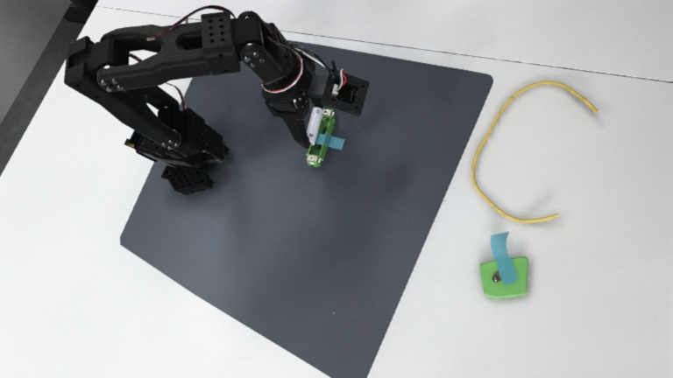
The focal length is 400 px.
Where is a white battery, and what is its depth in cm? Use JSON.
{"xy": [315, 121], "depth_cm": 52.9}
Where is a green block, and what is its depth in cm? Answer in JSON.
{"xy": [504, 277], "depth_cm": 43.1}
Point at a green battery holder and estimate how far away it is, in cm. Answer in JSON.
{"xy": [315, 160], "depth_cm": 54.6}
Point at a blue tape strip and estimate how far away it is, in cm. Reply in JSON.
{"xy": [336, 144], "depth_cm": 55.9}
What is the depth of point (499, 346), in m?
0.42
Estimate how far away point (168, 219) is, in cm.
61.7
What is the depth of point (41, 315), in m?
0.64
